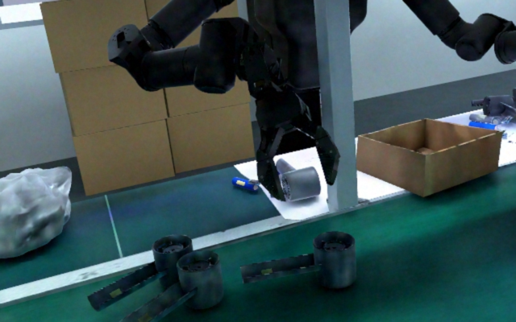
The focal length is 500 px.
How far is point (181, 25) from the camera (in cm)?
112.4
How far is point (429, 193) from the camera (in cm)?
96.6
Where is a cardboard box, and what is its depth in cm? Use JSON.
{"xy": [459, 147], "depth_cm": 97.2}
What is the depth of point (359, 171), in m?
1.121
